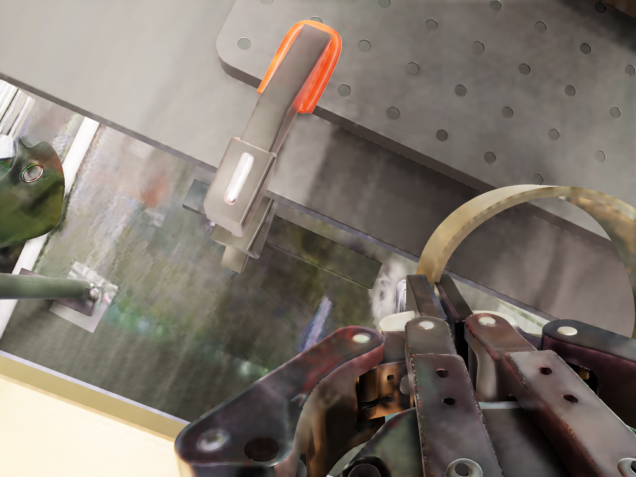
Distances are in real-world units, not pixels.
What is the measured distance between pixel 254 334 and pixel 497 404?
3.194 feet

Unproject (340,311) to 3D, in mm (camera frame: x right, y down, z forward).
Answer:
(50, 167, 1064)

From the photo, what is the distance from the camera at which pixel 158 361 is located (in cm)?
100.8

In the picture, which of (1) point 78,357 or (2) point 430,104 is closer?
(2) point 430,104

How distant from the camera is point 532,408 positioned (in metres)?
0.089

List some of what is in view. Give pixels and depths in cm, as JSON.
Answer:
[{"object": "tape roll", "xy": [599, 207], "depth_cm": 15.4}]

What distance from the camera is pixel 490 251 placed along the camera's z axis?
0.235 m

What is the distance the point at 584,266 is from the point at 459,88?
0.365 feet

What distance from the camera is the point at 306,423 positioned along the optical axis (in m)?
0.096

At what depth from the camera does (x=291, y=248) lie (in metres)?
0.971

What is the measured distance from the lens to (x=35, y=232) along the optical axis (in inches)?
36.37

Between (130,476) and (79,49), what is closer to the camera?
(130,476)

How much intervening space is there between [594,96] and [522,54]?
0.141ft

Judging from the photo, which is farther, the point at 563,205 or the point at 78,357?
the point at 78,357

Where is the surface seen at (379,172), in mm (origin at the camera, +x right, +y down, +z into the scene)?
(31, -33, 233)

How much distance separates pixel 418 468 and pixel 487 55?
21.2 cm

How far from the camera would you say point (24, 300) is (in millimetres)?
993

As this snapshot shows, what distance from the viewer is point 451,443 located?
0.254 ft
